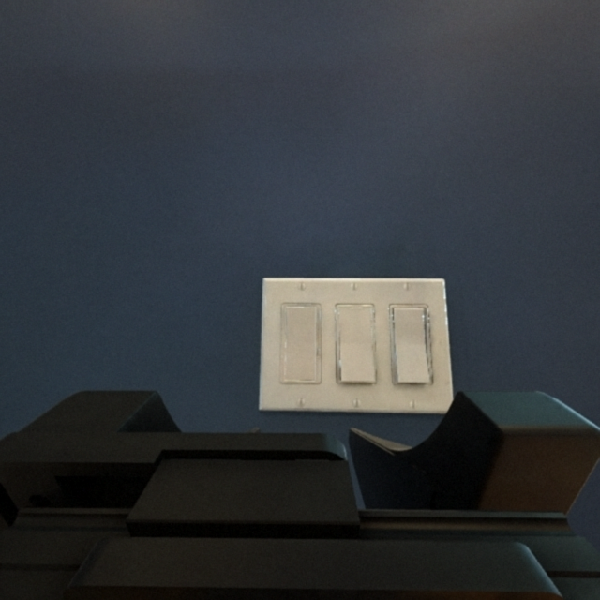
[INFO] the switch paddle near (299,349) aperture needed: 0.025 meters.
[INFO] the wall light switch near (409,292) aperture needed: 0.111 meters.
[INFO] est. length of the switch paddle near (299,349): 0.061 meters.
